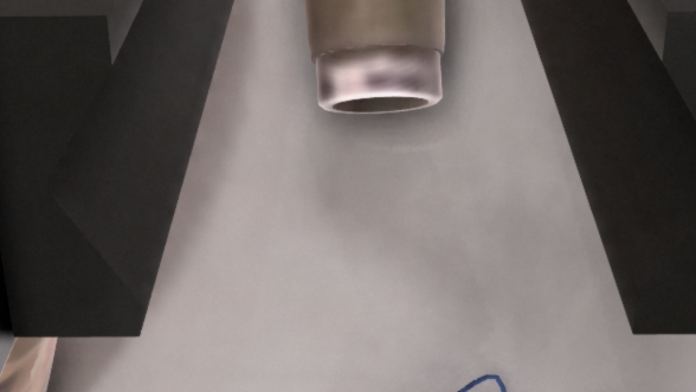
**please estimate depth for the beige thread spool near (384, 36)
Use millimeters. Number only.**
151

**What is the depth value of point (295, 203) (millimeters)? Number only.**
168

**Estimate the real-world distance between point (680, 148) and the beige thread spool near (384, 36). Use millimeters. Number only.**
77

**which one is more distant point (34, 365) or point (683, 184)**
point (34, 365)

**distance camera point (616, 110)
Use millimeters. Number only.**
90

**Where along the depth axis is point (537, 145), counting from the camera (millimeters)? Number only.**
163

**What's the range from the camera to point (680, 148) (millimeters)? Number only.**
78

